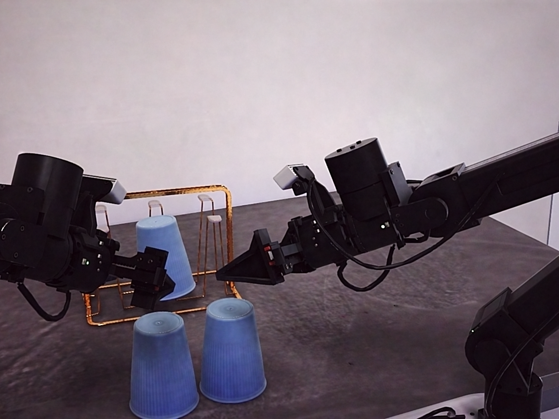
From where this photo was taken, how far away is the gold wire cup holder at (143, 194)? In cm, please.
Looks like 112.8 cm.
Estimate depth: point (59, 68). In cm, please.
Depth: 137.3 cm.
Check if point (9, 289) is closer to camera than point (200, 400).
No.
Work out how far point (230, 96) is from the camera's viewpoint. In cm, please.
151.7 cm from the camera.
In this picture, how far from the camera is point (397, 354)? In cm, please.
That's 102.3 cm.
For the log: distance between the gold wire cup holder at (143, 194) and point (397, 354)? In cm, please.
About 43.5 cm.
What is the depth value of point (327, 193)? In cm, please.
The depth is 84.2 cm.
